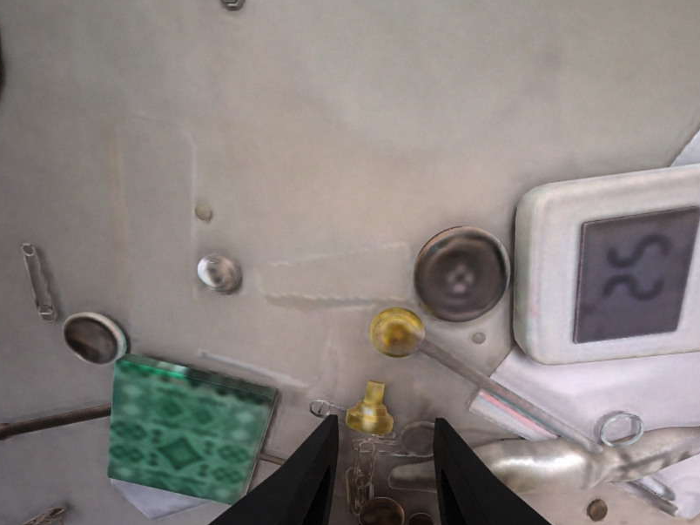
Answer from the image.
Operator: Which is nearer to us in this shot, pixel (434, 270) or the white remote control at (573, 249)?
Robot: white remote control at (573, 249)
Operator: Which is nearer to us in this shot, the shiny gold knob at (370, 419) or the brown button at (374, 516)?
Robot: shiny gold knob
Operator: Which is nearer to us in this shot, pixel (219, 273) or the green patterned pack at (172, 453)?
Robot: pixel (219, 273)
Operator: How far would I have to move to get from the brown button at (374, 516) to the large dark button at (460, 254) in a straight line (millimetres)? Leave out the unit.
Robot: 121
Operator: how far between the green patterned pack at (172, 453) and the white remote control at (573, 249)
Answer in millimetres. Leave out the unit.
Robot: 164
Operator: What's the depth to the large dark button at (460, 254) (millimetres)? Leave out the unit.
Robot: 92
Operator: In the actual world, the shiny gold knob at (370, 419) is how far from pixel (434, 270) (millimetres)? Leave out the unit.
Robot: 57
